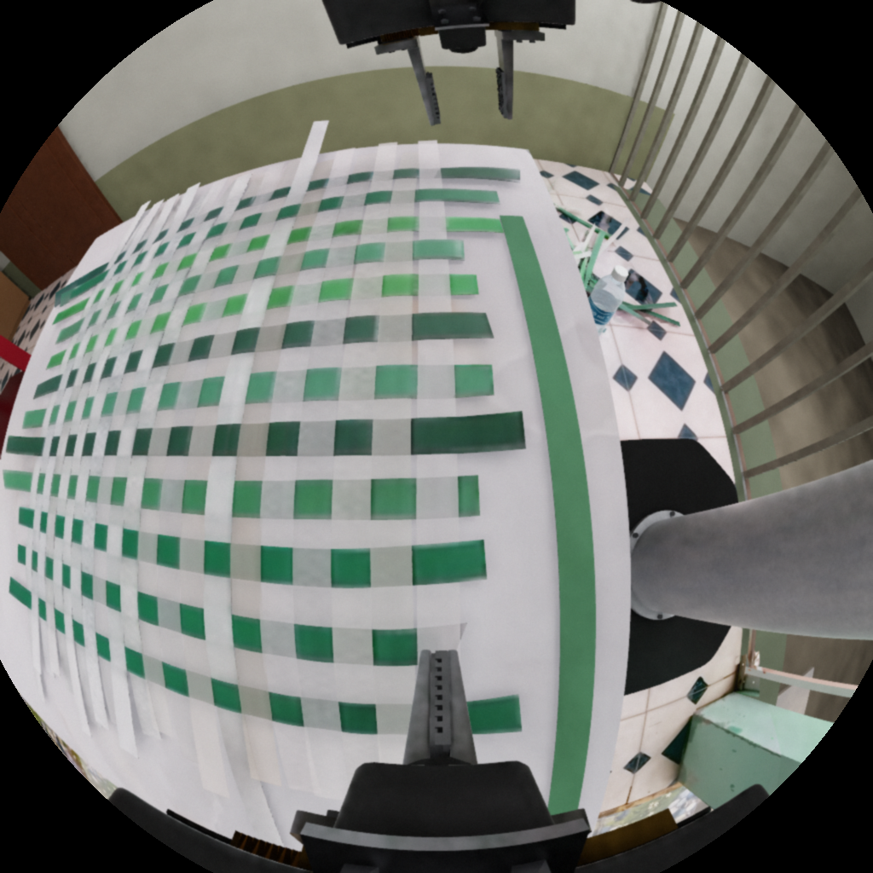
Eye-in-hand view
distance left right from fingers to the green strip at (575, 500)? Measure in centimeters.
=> Right by 6.1 cm.
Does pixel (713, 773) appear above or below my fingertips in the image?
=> Below.
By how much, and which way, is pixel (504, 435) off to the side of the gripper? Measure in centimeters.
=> Right by 2.9 cm.
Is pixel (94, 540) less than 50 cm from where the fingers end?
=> Yes.
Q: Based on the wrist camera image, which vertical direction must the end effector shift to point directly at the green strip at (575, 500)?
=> Up.
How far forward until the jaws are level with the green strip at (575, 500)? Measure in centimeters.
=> 4.8 cm.
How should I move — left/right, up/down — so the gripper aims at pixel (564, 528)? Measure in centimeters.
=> Right by 5.5 cm, up by 3.7 cm.
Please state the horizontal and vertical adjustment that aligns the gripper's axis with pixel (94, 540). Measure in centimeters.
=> Left by 22.1 cm, up by 1.2 cm.
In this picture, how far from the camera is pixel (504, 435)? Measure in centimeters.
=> 14.6 cm.
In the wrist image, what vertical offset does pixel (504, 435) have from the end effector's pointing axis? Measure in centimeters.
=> Up by 7.6 cm.
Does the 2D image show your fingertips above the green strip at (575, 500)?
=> No.
